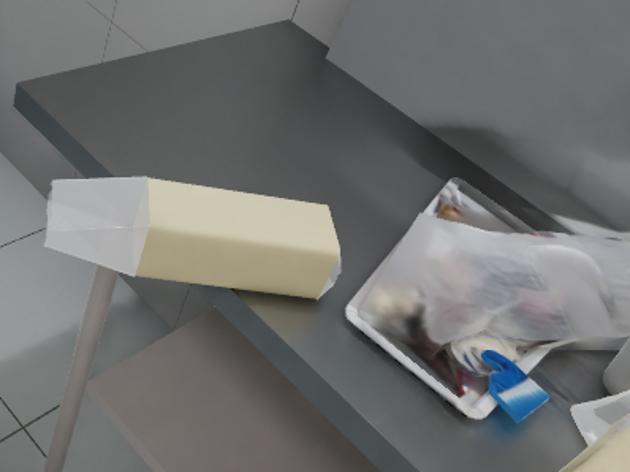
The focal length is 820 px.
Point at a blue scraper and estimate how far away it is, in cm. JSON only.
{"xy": [523, 392], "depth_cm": 88.2}
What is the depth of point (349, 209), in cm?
109.4
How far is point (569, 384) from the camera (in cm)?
94.4
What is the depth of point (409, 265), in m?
0.965
